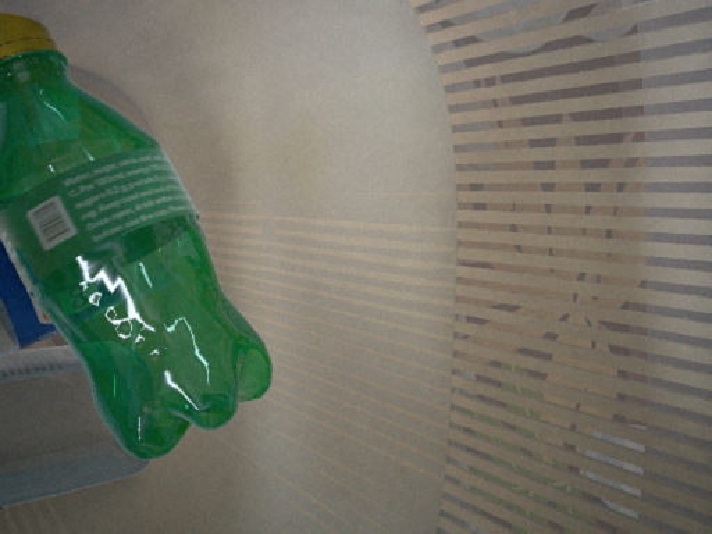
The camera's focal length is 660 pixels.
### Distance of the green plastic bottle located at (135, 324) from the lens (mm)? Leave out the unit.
207

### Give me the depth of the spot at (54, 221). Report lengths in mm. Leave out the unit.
201

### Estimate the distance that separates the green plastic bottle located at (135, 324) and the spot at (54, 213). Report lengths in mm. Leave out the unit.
41

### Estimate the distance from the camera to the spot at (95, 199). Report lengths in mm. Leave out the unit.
203

